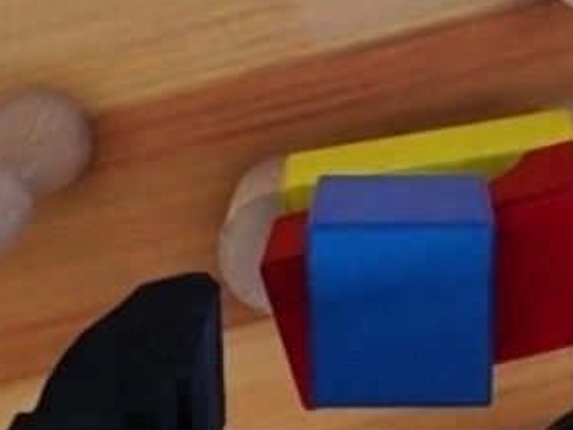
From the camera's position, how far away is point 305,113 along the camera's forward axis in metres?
0.33

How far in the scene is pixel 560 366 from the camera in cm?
34.4

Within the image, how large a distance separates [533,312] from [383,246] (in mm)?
45

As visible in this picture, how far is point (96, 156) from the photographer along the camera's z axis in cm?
33.6

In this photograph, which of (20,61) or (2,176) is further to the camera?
(20,61)

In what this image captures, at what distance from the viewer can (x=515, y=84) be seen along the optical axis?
1.061 feet

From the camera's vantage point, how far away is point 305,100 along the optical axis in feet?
1.08

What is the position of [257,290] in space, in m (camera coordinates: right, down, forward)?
(-0.006, 0.017, 0.311)

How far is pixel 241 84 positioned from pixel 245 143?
0.045 ft

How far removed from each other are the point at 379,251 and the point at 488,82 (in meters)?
0.12

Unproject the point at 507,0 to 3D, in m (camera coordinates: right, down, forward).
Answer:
(0.050, -0.048, 0.318)

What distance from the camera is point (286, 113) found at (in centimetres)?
32.9

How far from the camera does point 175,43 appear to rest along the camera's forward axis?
32.6 centimetres

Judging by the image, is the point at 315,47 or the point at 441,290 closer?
the point at 441,290

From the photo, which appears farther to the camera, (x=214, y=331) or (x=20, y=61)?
(x=20, y=61)

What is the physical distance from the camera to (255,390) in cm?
35.2

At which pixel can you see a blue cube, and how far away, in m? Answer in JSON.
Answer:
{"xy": [410, 320], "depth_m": 0.217}

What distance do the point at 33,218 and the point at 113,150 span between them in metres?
0.03
